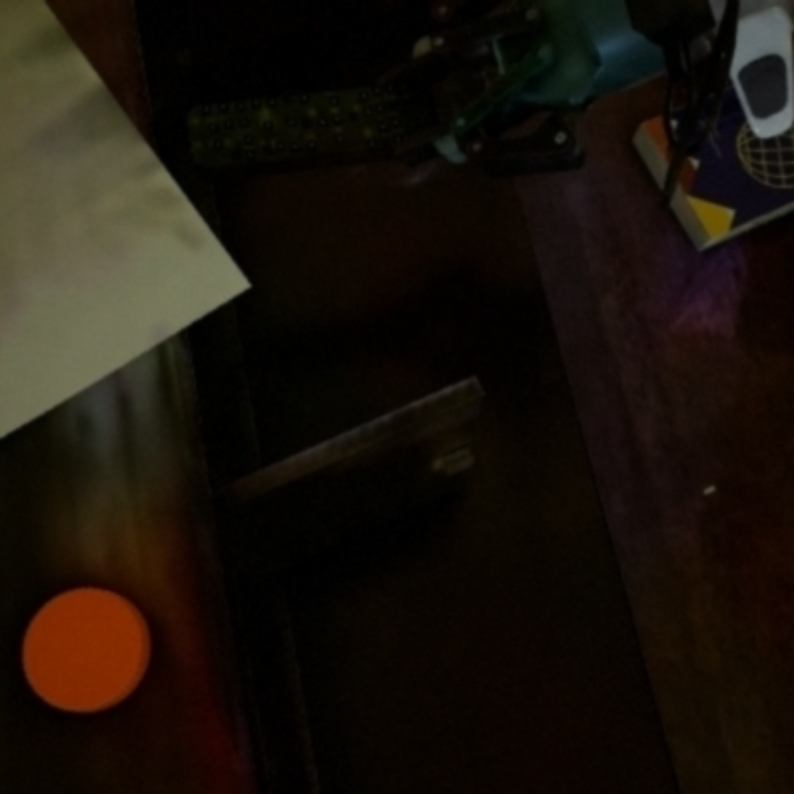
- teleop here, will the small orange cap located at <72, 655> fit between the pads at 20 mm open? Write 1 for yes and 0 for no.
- 0
